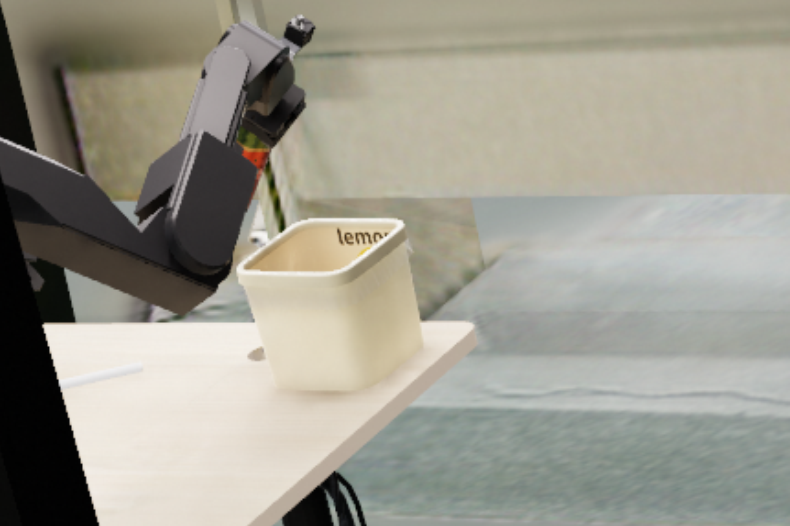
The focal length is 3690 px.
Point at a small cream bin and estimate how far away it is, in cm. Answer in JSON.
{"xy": [354, 290], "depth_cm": 415.5}
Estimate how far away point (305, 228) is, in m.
4.316
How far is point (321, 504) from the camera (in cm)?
415.1
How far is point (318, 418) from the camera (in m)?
4.152
